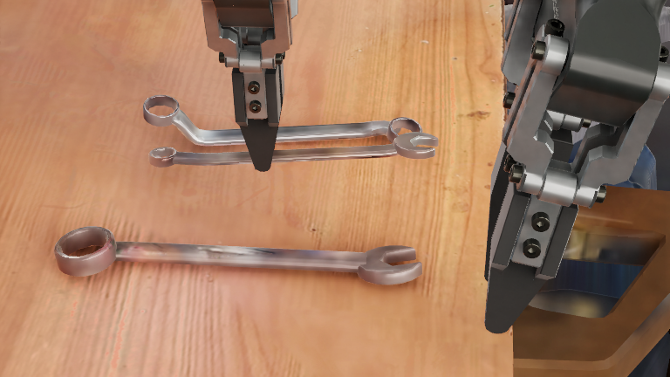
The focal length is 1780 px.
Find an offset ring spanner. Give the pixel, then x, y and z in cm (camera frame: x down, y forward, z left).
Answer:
(390, 130), at (-2.9, 90.1, -2.8)

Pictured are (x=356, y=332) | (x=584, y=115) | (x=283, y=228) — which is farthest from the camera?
(x=283, y=228)

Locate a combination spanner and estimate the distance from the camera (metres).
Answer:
[378,261], 0.817 metres

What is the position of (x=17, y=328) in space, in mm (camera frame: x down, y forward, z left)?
(62, 788, 141)

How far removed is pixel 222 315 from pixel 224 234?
64 mm

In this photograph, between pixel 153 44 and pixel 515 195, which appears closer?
pixel 515 195

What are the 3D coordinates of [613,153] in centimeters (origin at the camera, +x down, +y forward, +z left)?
(-1.0, 50.8, -7.9)

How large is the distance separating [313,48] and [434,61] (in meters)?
0.069

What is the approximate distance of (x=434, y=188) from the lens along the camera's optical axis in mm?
881

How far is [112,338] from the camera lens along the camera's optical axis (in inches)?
30.78

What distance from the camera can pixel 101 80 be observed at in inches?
38.26

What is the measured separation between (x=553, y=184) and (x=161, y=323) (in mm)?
316

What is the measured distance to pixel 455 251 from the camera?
2.739 ft

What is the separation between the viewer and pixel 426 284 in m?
0.814

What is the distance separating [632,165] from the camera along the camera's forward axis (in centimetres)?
50.8

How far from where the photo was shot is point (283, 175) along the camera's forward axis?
2.922ft

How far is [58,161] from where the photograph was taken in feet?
2.965

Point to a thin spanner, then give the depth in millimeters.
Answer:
(407, 146), 843 millimeters

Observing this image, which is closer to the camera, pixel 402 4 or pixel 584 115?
pixel 584 115

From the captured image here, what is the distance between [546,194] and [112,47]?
52.9cm
